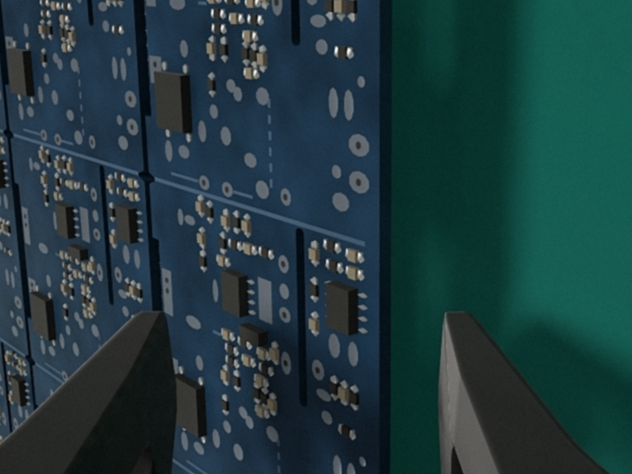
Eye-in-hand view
farther item, point (279, 245) vs point (10, 357)	Point (10, 357).
point (458, 368) distance from lens	10 centimetres.
true distance point (235, 404) to point (279, 245)	3 centimetres.
depth reading for point (235, 404)	14 centimetres.
point (9, 301) z-depth	20 centimetres.
measured distance point (458, 368) to point (9, 301)	12 centimetres.
point (53, 300) distance from viewpoint	18 centimetres.
viewer distance to point (288, 206)	12 centimetres.
